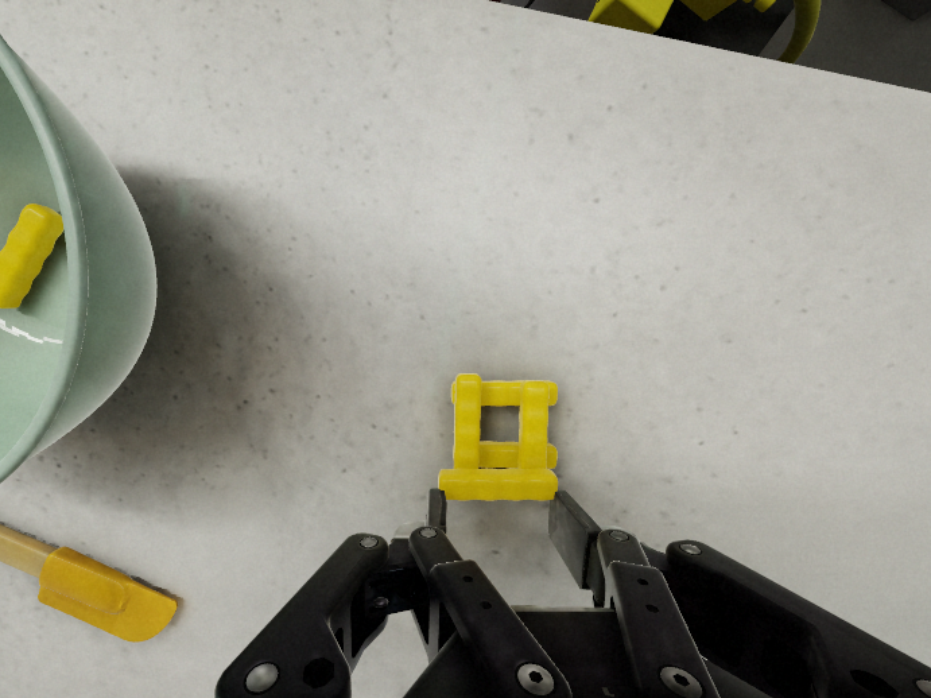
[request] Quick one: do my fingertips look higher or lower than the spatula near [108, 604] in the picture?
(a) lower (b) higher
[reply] b
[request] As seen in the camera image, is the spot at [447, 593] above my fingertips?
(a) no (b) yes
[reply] a
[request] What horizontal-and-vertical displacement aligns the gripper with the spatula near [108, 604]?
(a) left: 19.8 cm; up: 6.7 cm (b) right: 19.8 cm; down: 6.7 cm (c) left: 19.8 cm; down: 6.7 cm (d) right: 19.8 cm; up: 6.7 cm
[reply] c
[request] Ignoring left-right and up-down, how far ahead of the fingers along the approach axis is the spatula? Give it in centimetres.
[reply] 2.2 cm
